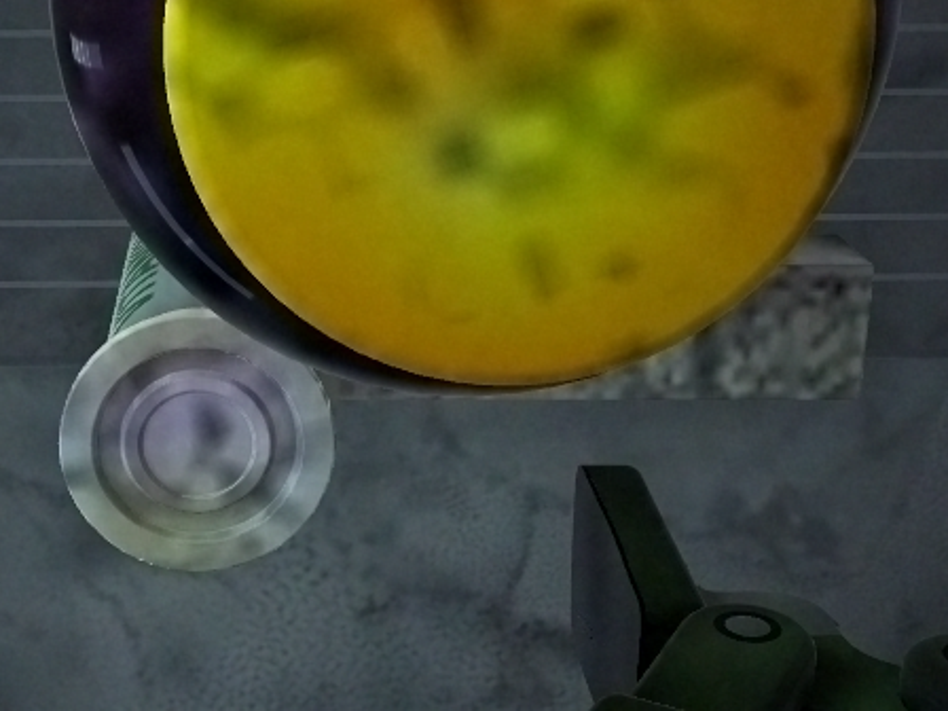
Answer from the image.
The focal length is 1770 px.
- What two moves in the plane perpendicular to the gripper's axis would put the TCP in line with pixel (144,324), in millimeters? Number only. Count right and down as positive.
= [-17, -19]
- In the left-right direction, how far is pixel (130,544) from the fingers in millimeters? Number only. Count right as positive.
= -19
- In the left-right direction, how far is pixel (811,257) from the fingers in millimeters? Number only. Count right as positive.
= 88
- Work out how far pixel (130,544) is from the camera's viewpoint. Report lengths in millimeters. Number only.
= 227
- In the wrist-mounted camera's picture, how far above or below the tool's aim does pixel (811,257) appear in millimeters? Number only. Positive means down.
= -5
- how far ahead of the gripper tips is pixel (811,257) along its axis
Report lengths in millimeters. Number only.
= 91
